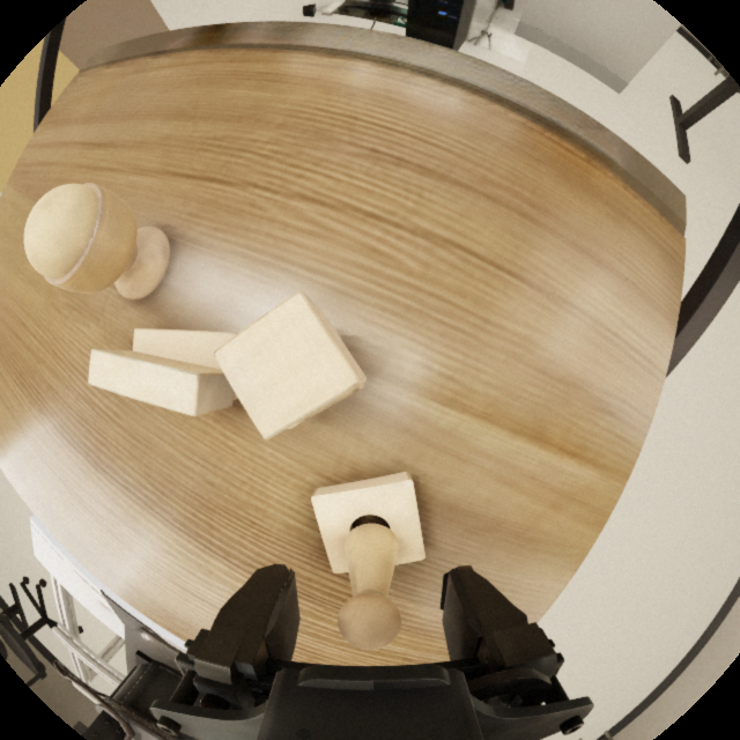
### What is the depth value of point 345,360? Roughly is fine.
About 8 cm.

### What distance is point 214,629 from the camera at? Roughly is fine.
About 6 cm.

### Estimate depth: the square block at 356,497. Roughly is fine.
About 13 cm.

### Camera distance of the wooden egg cup at 143,260? Roughly is fine.
About 13 cm.

### the depth at the wooden cube at 303,363? Roughly is fine.
About 8 cm.

